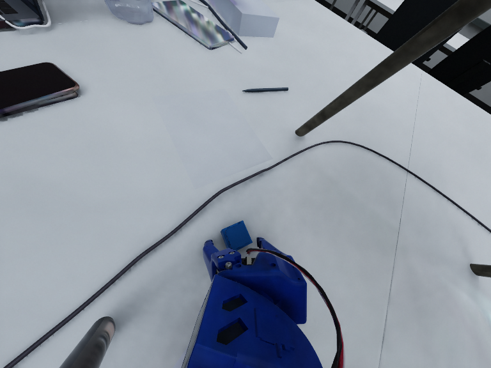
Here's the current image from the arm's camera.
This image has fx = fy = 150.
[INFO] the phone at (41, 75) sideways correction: 12.6 in to the left
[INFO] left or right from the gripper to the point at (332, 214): right
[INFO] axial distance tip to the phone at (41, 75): 1.8 in
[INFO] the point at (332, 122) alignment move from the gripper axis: 9.2 in to the right, then 8.9 in up
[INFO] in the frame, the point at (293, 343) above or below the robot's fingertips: below
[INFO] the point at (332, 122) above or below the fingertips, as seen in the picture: above
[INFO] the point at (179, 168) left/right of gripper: left
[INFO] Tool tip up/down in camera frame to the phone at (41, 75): up
